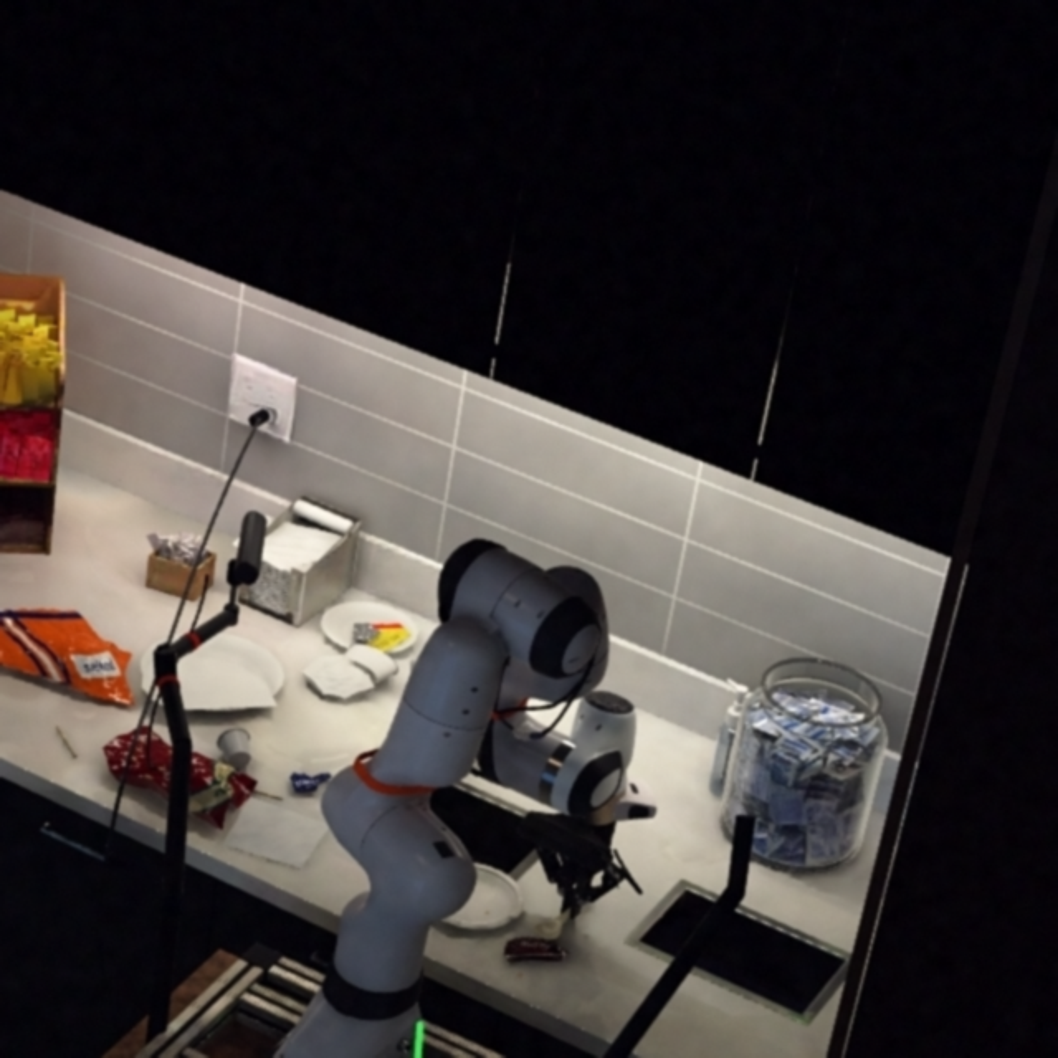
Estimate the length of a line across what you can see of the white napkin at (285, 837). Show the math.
Real span ≈ 12.0 cm
Edge pixels: (236, 820), (315, 847)
Apparent span = √((315 − 236)² + (847 − 820)²) = 83 px
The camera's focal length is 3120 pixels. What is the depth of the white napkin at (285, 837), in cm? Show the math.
Distance = focal length × real span / apparent span = 3120 × 12.0 / 83 = 451.1 cm
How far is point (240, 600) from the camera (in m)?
4.914
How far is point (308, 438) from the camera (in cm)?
495.8
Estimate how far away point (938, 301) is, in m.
3.941
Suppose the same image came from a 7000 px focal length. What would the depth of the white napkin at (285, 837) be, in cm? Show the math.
Distance = focal length × real span / apparent span = 7000 × 12.0 / 83 = 1012.0 cm
